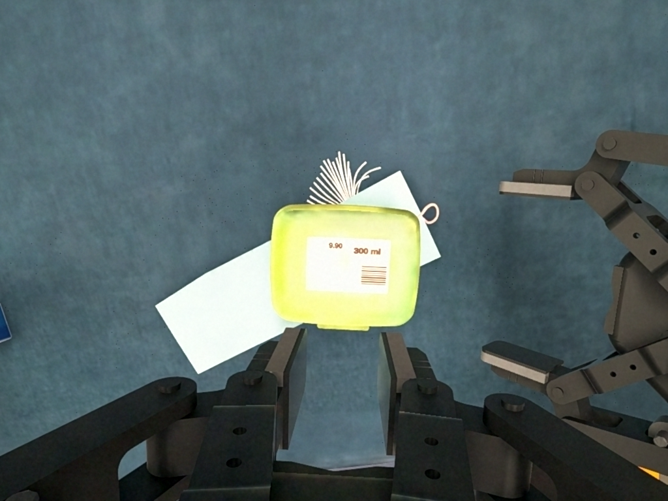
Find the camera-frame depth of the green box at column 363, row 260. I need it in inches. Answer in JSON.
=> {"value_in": 10.8}
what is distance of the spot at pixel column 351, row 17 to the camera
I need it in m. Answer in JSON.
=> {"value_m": 0.321}
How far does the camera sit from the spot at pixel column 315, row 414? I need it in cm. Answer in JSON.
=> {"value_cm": 37.0}
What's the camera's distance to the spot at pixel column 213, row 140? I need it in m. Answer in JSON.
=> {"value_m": 0.338}
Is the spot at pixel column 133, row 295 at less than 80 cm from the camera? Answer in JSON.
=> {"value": true}
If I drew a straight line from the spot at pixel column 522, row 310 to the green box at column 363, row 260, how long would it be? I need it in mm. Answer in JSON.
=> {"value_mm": 150}
